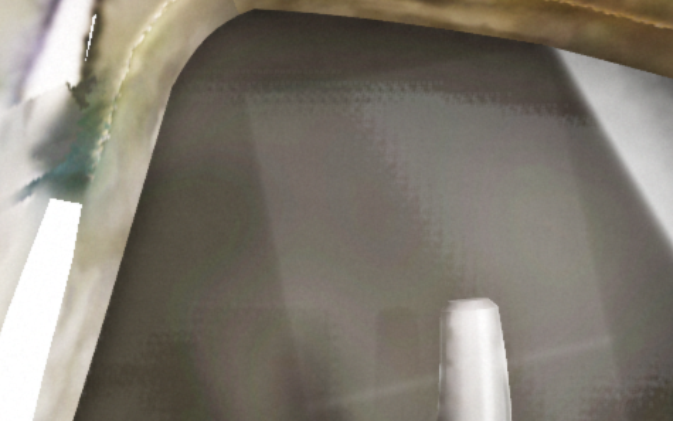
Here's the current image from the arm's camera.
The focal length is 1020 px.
- Which is further into the scene, the spot at pixel (430, 406) or the spot at pixel (2, 160)?
= spot at pixel (430, 406)
- Which is further into the scene, the spot at pixel (634, 330) or the spot at pixel (71, 159)?
= spot at pixel (634, 330)
- Please give distance of the spot at pixel (357, 342) from the spot at pixel (71, 159). (Unit: inches)
= 2.2
- How far into the scene is the spot at pixel (357, 342), counting from the camera? (Unit: inches)
= 6.7
- Roughly how far is the spot at pixel (430, 406) from the spot at pixel (634, 330) in the actual scene? (Unit: inches)
= 1.5
- I'm checking: the spot at pixel (259, 380) further than 4 inches from the camera? Reply YES or NO.
= YES
- Along the viewing direction, how far away is the spot at pixel (516, 107)? (Unit: inches)
= 7.0
